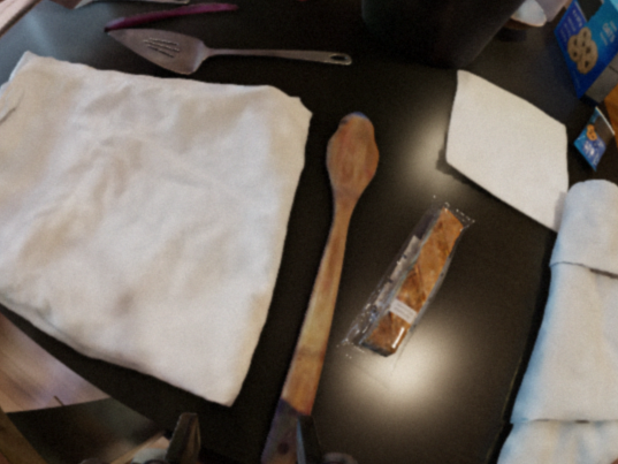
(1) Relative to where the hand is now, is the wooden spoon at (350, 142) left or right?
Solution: right
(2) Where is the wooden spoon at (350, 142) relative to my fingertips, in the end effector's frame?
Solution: 0.085 m to the right, 0.158 m up, 0.159 m forward
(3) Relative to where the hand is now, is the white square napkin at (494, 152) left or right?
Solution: right
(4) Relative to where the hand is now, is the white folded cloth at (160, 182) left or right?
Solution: left
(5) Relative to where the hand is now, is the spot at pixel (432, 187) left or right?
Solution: right
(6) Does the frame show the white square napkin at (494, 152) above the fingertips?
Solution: yes
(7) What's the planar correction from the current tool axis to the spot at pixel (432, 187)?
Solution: 0.159 m to the right, 0.117 m up
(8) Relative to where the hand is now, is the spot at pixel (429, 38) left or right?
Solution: right
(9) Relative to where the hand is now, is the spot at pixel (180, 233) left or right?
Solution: left
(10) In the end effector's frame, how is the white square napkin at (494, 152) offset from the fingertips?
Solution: 0.244 m to the right, 0.153 m up, 0.160 m forward
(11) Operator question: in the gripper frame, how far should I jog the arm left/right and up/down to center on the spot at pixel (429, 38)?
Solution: 0.185 m to the right, 0.277 m up
